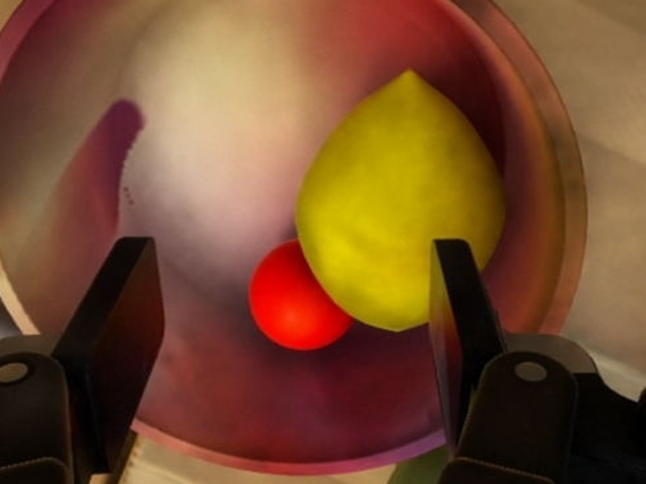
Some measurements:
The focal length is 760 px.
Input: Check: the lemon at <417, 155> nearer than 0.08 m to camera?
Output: No
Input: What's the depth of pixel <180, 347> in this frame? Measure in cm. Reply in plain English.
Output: The distance between the lens and pixel <180, 347> is 19.3 cm.
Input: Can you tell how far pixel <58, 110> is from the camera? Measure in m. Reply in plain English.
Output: Measured from the camera, pixel <58, 110> is 0.166 m away.
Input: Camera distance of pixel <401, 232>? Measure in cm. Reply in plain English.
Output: Pixel <401, 232> lies at roughly 14.8 cm from the camera.
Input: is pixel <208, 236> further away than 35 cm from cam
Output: No
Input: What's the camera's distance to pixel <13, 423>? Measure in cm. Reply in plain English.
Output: The range from the camera to pixel <13, 423> is 8.8 cm.
